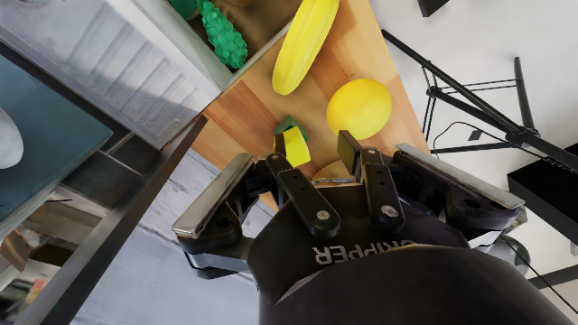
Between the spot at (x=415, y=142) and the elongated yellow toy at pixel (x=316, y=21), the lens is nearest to the elongated yellow toy at pixel (x=316, y=21).
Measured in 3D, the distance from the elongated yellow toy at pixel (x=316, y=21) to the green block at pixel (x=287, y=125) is 9.6 cm.
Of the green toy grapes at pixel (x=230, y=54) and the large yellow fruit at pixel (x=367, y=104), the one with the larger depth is the green toy grapes.
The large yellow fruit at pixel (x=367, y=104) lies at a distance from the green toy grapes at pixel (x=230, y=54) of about 18.2 cm.
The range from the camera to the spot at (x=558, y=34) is 72.3 cm.
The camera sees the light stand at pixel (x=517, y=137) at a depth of 49.8 cm.
